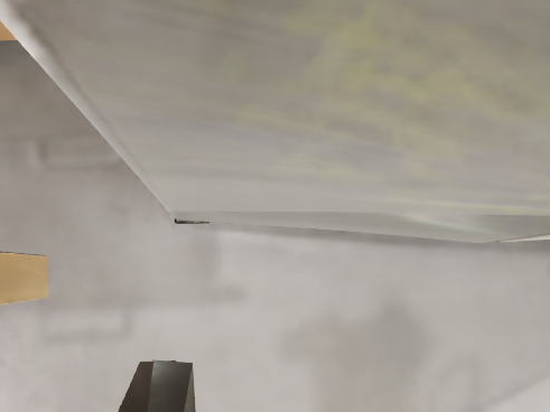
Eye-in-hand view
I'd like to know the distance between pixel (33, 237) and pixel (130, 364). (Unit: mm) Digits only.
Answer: 207
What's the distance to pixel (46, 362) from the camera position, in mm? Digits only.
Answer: 1034
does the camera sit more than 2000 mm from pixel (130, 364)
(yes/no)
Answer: no
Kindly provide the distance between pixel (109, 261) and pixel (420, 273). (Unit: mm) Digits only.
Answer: 408
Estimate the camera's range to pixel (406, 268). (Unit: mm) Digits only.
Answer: 1076
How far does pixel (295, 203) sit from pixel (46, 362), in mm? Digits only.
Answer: 500
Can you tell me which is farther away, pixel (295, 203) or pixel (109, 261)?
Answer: pixel (109, 261)
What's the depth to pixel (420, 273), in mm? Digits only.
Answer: 1076
